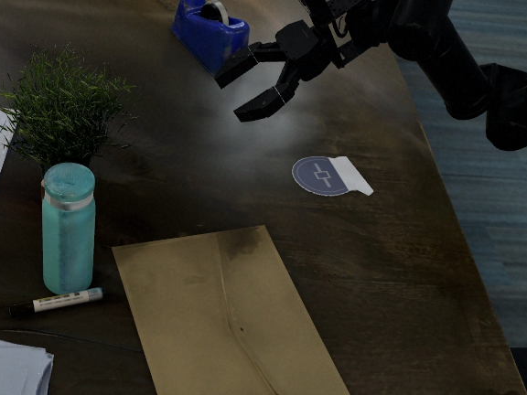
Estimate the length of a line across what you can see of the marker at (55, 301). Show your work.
Real size ≈ 10.9 cm
Edge pixels: (9, 311), (88, 295)
Apparent size = √((88 - 9)² + (311 - 295)²) = 81 px
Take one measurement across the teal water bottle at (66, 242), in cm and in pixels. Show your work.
Real size ≈ 6.8 cm
Edge pixels: (43, 242), (94, 242)
Apparent size = 94 - 43 = 51 px
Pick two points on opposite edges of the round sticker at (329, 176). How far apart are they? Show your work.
Real size ≈ 12.7 cm
Edge pixels: (293, 176), (361, 176)
Apparent size = 361 - 293 = 68 px
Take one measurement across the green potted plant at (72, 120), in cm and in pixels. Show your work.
Real size ≈ 16.1 cm
Edge pixels: (17, 80), (105, 145)
Apparent size = √((105 - 17)² + (145 - 80)²) = 109 px
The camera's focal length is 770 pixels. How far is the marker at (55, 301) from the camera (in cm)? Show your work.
Depth = focal length × real size / apparent size = 770 × 10.9 / 81 = 103.6 cm
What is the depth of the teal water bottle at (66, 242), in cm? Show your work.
Depth = focal length × real size / apparent size = 770 × 6.8 / 51 = 102.7 cm
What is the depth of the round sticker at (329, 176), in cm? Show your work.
Depth = focal length × real size / apparent size = 770 × 12.7 / 68 = 143.8 cm
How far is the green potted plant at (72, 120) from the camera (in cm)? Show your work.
Depth = focal length × real size / apparent size = 770 × 16.1 / 109 = 113.7 cm
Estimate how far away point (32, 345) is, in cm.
102.6
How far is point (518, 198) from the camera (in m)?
2.600
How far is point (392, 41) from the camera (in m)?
1.162
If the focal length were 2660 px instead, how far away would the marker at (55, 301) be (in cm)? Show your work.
Depth = focal length × real size / apparent size = 2660 × 10.9 / 81 = 358.0 cm
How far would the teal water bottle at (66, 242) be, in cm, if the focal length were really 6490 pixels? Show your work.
Depth = focal length × real size / apparent size = 6490 × 6.8 / 51 = 865.3 cm
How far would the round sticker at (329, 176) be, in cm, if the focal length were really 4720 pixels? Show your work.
Depth = focal length × real size / apparent size = 4720 × 12.7 / 68 = 881.5 cm
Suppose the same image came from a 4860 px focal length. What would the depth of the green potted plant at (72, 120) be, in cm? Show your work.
Depth = focal length × real size / apparent size = 4860 × 16.1 / 109 = 717.9 cm
